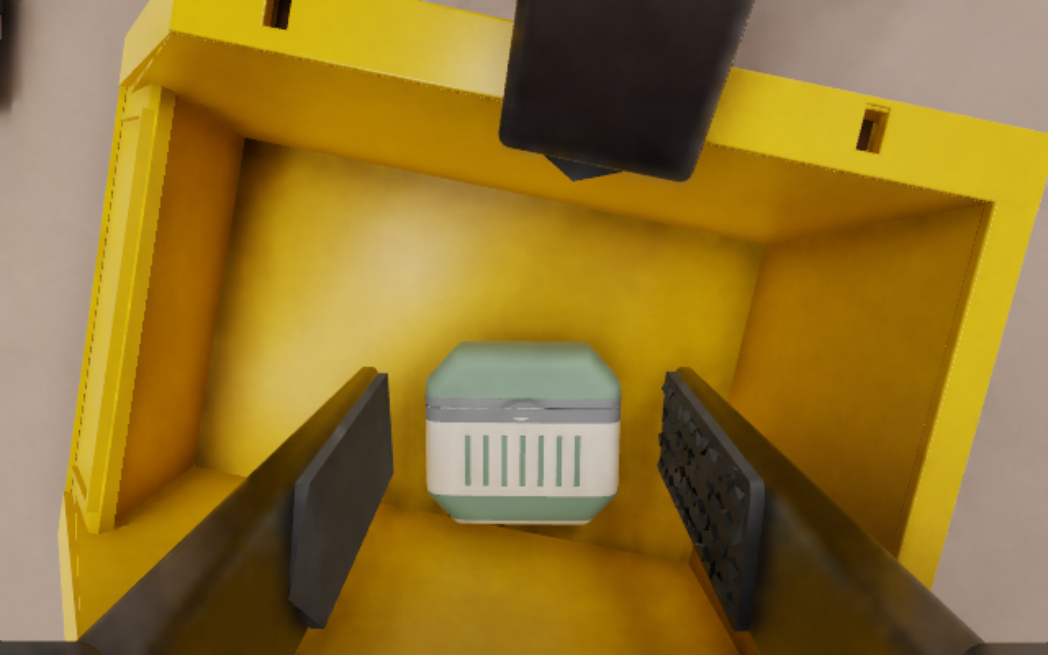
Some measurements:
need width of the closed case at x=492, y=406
45 mm
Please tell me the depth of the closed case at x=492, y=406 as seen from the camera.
134 mm
